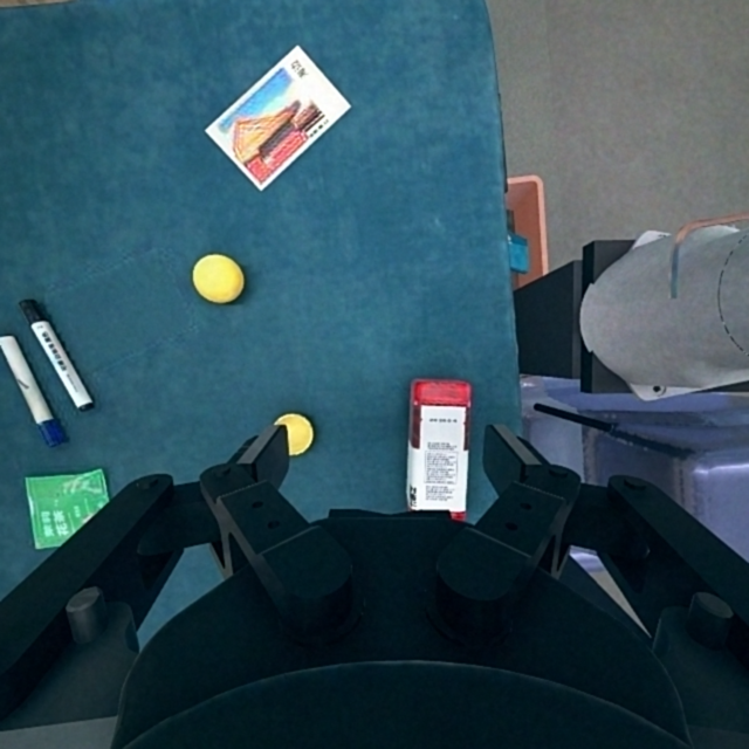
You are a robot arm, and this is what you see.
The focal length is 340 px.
Prompt: Which way should you move, and how far in each direction, so you point directly at the rectangular picture card near [293, 86]?
Response: 103 mm left / 296 mm up.

Prompt: How far should the hand move laterally to line up with the yellow ball?
Response: 176 mm left.

Prompt: Robot, how far are your fingertips from the red bottle near [440, 420]?
Response: Approximately 201 mm.

Prompt: What translation, sideways and vertical only, points the jaws at the spot at pixel [138, 268]?
Response: 289 mm left / 93 mm up.

Prompt: Left/right offset of the white marker near [56, 355] with respect to the end effector?
Response: 378 mm left.

Prompt: Fingertips to the spot at pixel [537, 345]: how far?
Response: Approximately 412 mm.

Prompt: How distant is the spot at pixel [170, 279] from the gripper fingertips?
Response: Approximately 377 mm.

